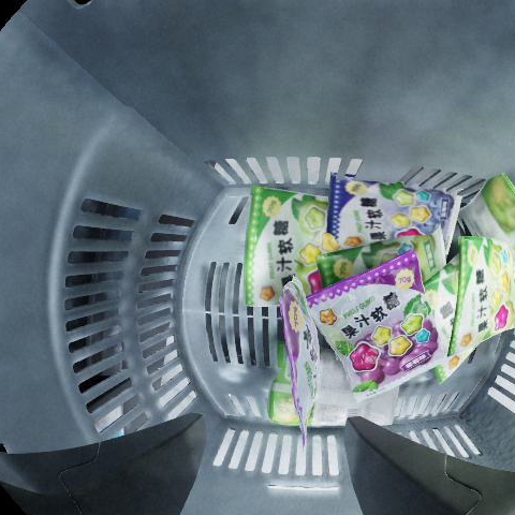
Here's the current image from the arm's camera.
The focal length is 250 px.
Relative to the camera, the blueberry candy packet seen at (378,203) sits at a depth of 0.21 m.
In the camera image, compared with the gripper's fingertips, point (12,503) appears lower.
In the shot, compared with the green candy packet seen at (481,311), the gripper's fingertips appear lower.
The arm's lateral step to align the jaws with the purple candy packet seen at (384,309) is 0.08 m to the right.
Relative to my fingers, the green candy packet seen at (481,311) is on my right.
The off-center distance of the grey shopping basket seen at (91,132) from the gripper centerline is 0.10 m to the left.
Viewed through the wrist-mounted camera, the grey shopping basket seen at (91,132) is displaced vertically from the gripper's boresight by 0.12 m up.
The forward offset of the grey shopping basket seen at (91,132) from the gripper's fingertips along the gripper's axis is 0.02 m.
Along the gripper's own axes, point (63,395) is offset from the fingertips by 0.14 m to the left, 0.03 m down and 0.04 m forward.
